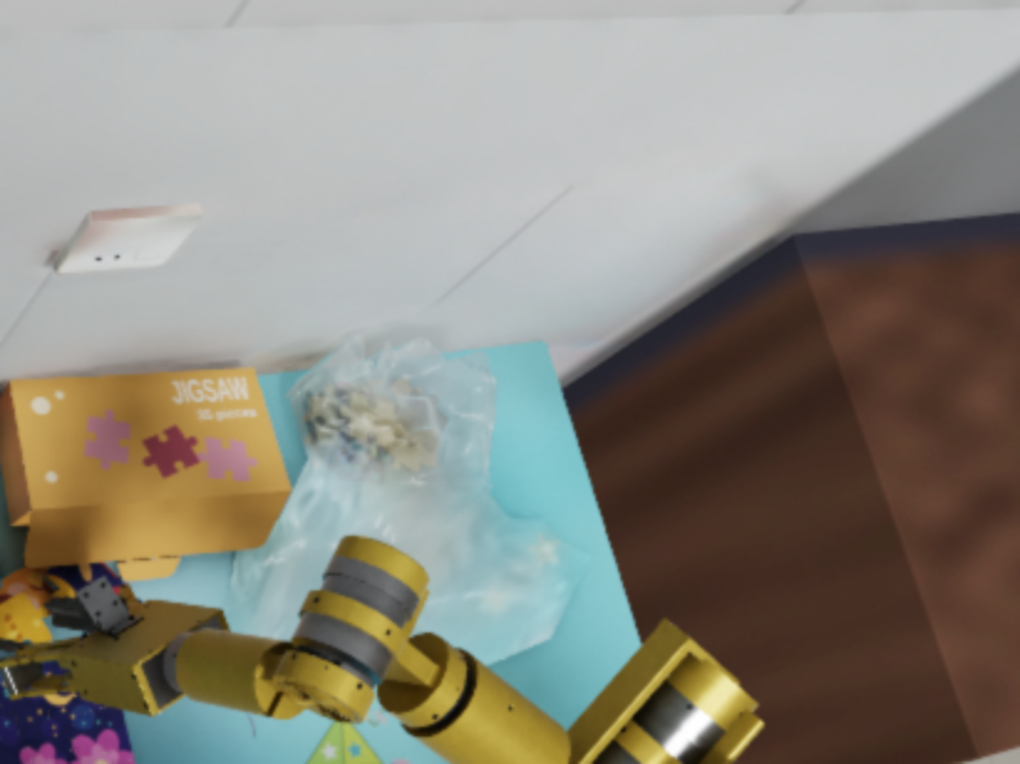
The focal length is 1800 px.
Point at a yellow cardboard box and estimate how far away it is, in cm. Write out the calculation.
Pixel: (78, 440)
Edges: (5, 484), (284, 468)
Size in the image = √((284 − 5)² + (484 − 468)²) = 279 px
Real size ≈ 23.6 cm
Distance = focal length × real size / size in the image = 1800 × 23.6 / 279 = 152.3 cm
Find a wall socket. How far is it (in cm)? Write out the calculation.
Pixel: (142, 231)
Edges: (67, 243), (190, 232)
Size in the image = √((190 − 67)² + (243 − 232)²) = 123 px
Real size ≈ 8.5 cm
Distance = focal length × real size / size in the image = 1800 × 8.5 / 123 = 124.4 cm
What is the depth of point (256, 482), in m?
1.51
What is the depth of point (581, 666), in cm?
165.1
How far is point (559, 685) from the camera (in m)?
1.64
